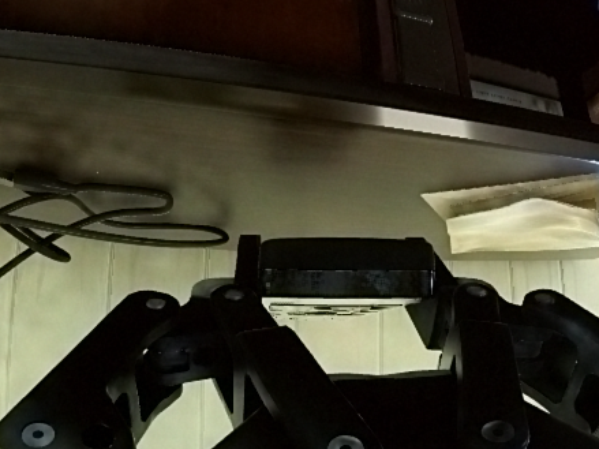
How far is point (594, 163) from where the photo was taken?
0.691 ft

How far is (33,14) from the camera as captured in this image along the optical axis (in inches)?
6.13

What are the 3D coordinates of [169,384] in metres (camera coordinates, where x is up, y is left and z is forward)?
(-0.040, 0.031, 0.117)

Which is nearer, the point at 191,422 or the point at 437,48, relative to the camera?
the point at 437,48

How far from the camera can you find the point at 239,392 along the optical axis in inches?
4.04

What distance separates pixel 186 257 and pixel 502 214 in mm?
268

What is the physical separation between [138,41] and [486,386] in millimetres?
155

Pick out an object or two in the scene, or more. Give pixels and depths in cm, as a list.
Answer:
- cable (41, 182): 22.4 cm
- white folded paper (528, 223): 30.5 cm

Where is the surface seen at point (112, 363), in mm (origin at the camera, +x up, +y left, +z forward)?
(-28, 36, 92)

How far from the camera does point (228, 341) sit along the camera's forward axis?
10.7 centimetres

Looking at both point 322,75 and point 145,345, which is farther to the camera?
point 322,75

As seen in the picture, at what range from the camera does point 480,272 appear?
52.1 cm

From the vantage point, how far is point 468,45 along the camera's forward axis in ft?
1.060

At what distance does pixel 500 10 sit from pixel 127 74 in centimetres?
24.2

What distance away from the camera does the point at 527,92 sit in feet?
1.267

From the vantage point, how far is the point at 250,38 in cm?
18.0

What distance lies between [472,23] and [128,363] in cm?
29.5

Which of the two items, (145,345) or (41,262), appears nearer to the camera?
(145,345)
